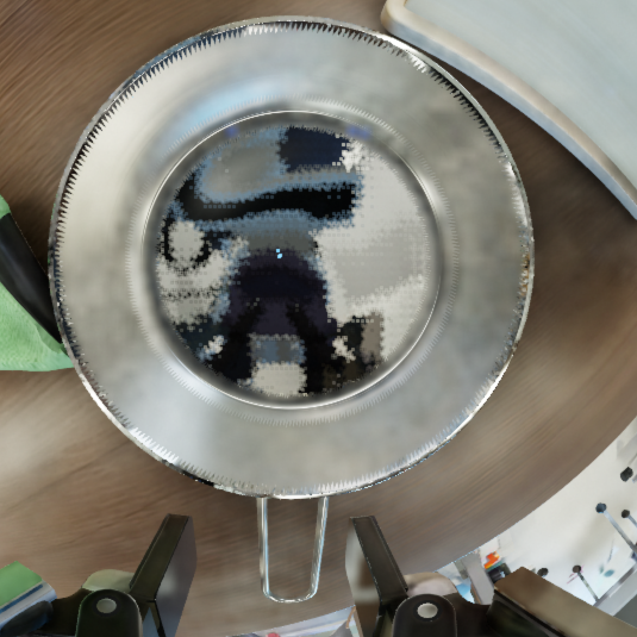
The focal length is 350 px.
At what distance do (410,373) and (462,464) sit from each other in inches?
2.28

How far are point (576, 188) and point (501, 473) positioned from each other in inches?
4.94

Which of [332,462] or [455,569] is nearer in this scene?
[332,462]

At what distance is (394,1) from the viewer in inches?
3.04

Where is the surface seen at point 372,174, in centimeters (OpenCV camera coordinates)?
(1.7, -4.3, 9.9)

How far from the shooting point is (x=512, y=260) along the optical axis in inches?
3.59

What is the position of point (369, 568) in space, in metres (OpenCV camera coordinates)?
(0.014, 0.059, 0.068)

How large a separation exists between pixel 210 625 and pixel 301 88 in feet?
0.900

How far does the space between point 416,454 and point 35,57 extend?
196 mm

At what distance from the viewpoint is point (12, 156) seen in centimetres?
8.3

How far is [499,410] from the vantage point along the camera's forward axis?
0.418ft

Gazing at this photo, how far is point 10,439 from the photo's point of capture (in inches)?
4.33

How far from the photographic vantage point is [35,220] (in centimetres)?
9.0

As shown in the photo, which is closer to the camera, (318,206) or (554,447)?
(318,206)

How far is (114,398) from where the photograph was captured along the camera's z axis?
0.288 ft

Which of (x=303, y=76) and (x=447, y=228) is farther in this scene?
(x=447, y=228)

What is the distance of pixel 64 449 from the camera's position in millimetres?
113

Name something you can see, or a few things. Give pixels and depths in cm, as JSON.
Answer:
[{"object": "silver pan", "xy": [310, 243], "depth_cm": 10.2}]
